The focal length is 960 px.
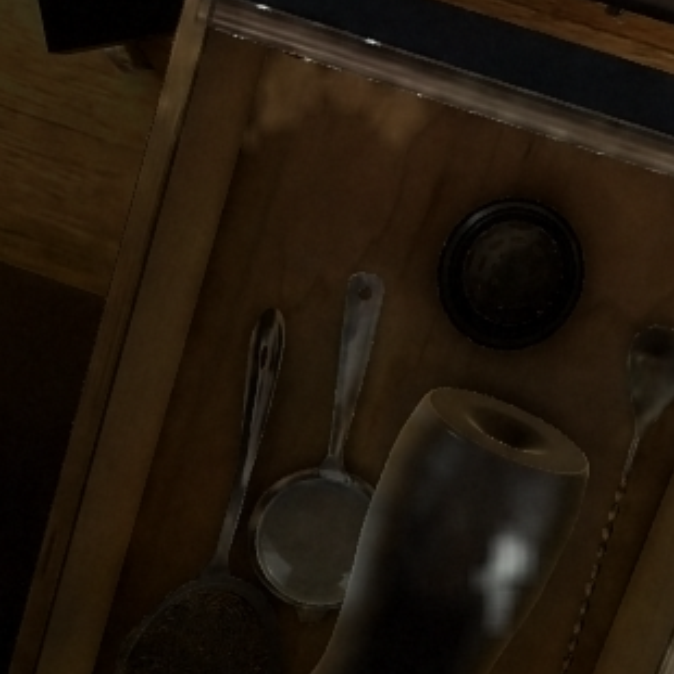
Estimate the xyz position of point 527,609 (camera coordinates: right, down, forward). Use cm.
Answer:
(8.1, 11.5, 40.4)

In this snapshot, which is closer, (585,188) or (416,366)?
(585,188)

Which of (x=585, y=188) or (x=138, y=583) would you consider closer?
(x=585, y=188)

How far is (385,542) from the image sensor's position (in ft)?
1.31

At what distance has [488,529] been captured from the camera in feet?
1.24

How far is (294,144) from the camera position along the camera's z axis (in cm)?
44.5

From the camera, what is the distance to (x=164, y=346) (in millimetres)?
445

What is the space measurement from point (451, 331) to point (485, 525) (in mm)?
106

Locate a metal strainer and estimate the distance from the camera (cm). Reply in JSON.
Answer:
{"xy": [281, 540], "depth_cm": 45.5}

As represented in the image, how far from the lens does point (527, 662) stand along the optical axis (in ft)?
1.56

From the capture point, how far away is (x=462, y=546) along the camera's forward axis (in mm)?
381

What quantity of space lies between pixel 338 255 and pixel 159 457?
0.14m

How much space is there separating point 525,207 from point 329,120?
0.326ft

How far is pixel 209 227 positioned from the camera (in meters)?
0.45

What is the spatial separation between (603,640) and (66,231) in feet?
2.75

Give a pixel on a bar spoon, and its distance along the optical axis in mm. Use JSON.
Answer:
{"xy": [662, 357], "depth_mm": 430}

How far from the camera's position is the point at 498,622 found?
0.40m

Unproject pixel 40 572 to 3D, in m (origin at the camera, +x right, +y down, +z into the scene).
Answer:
(-0.125, 0.100, 0.419)
